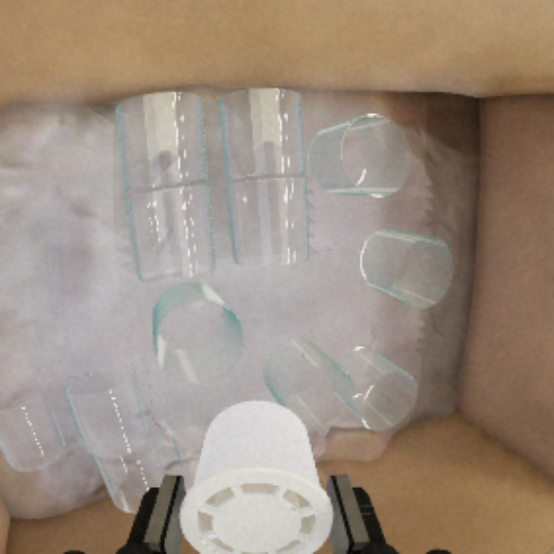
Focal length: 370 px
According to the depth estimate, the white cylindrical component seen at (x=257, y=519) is 111 mm from the camera.
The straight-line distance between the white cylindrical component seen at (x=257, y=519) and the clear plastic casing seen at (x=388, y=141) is 250 mm.
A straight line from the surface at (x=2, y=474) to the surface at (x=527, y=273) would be 497 mm long.
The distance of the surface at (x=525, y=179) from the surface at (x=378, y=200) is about 142 mm.
